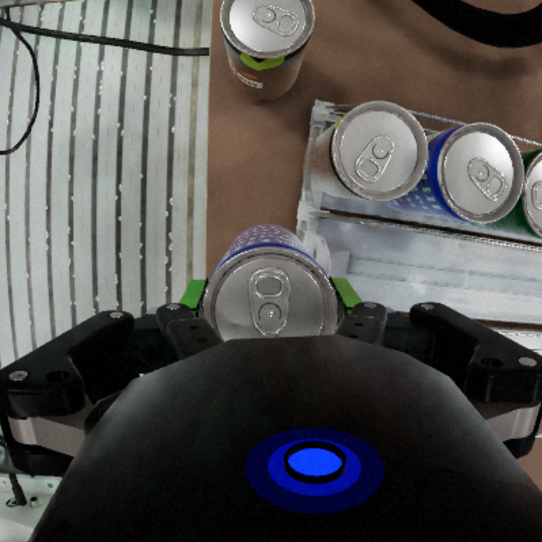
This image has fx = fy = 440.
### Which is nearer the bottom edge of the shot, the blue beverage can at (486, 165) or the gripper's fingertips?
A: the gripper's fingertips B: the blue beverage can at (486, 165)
A

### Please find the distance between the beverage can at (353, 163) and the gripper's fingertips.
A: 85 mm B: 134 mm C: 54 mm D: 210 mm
A

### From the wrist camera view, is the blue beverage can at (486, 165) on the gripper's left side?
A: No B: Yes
A

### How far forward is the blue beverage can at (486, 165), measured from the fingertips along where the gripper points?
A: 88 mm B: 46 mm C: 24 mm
C

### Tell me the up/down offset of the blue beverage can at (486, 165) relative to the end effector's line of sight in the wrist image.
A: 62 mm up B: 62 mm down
A

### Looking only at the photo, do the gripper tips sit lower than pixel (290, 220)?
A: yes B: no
A

